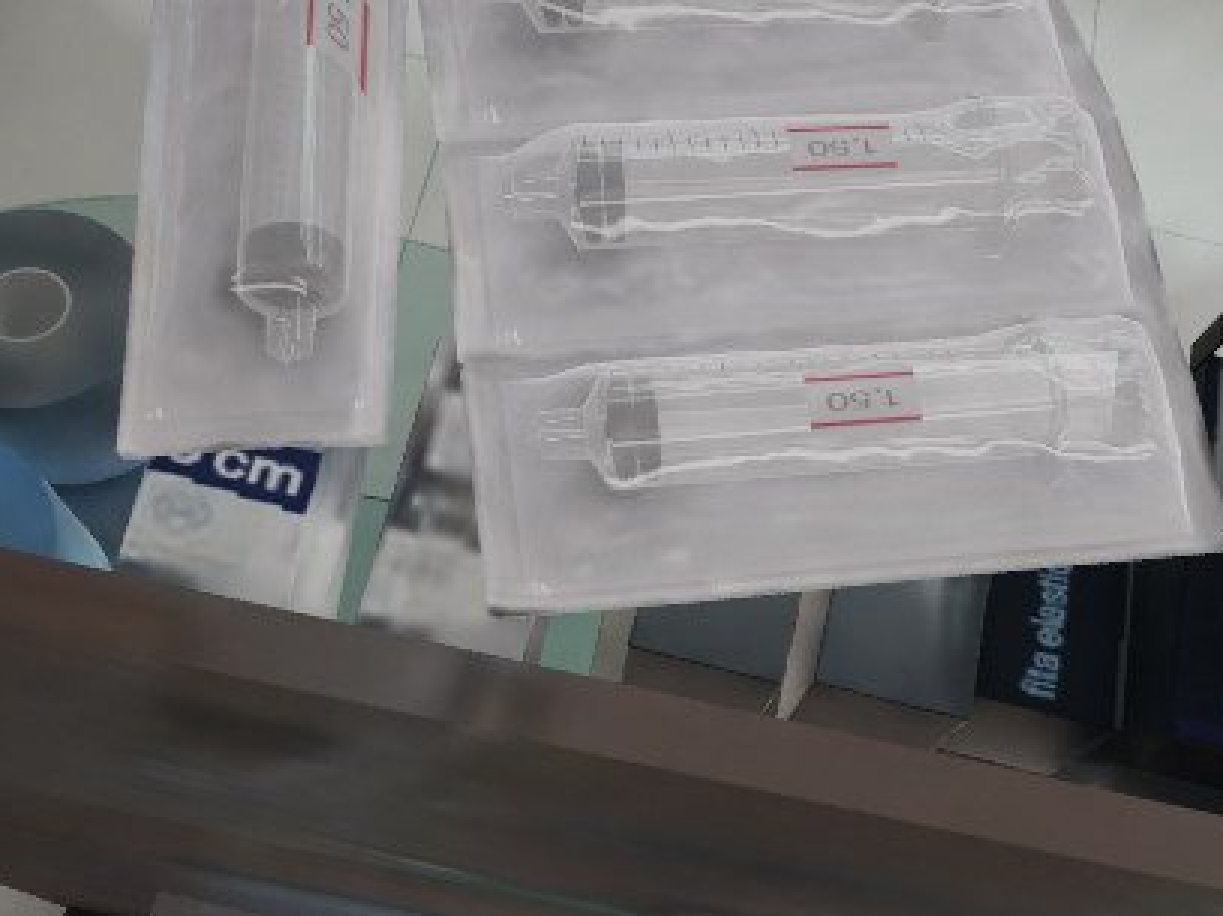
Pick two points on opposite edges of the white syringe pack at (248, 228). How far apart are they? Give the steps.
Actual span ≈ 4.8 cm
Edges: (135, 224), (399, 235)
Span in the image = √((399 - 135)² + (235 - 224)²) = 264 px
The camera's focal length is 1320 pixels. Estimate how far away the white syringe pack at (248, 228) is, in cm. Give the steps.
Distance = focal length · actual span / span in the image = 1320 · 4.8 / 264 = 24.0 cm
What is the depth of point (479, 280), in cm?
25.7
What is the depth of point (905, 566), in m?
0.249
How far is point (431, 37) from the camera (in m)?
0.276
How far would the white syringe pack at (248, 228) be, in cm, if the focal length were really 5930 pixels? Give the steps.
Distance = focal length · actual span / span in the image = 5930 · 4.8 / 264 = 107.8 cm
